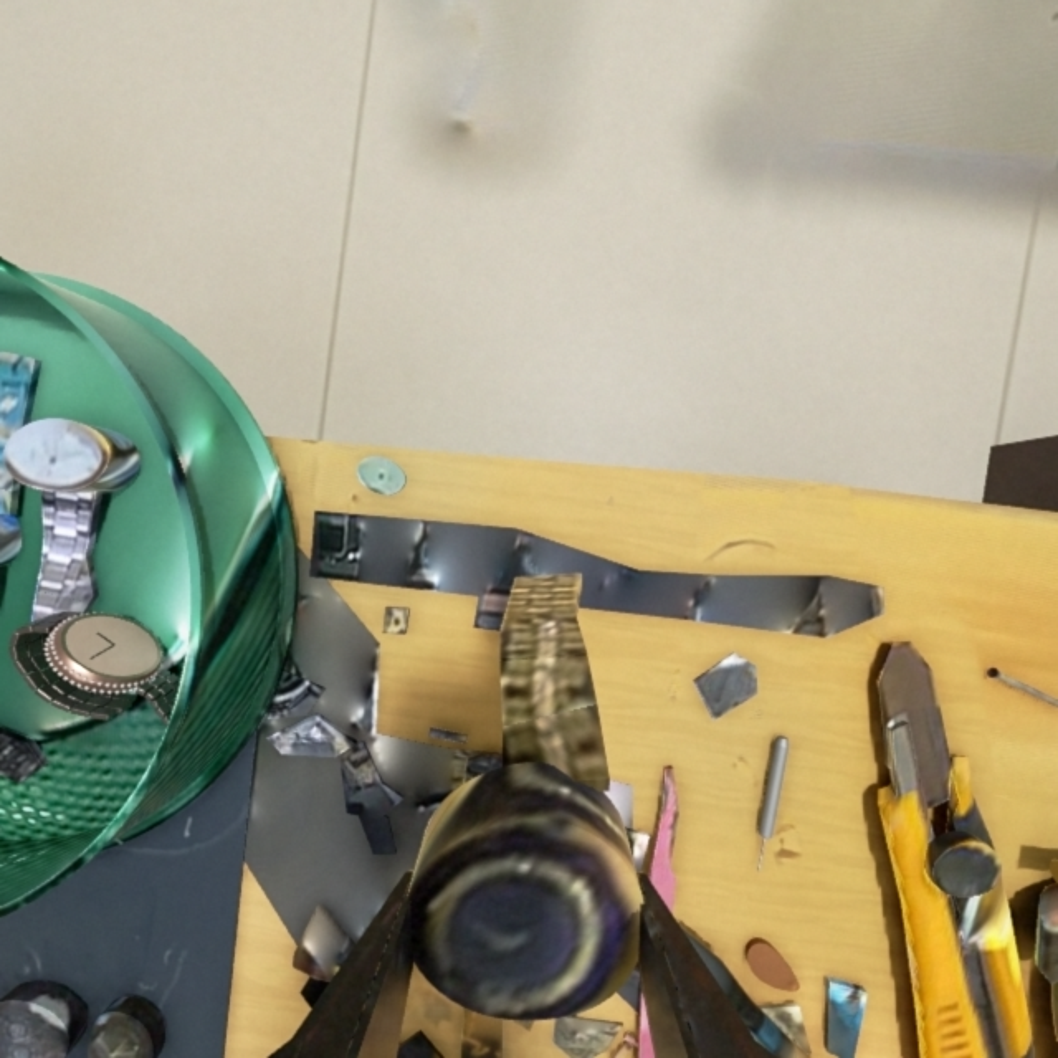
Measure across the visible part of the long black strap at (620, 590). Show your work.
Real span: about 24.6 cm
Opposite edges: (311, 559), (878, 616)
Span in pixels = sqrt((878 - 311)^2 + (616 - 559)^2) = 570 px
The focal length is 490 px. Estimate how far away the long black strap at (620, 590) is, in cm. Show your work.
Distance = focal length * real span / span in pixels = 490 * 24.6 / 570 = 21.1 cm
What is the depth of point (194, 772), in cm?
20.6
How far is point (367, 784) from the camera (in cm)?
22.1
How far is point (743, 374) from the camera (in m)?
0.456
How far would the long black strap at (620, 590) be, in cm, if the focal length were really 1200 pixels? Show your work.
Distance = focal length * real span / span in pixels = 1200 * 24.6 / 570 = 51.8 cm
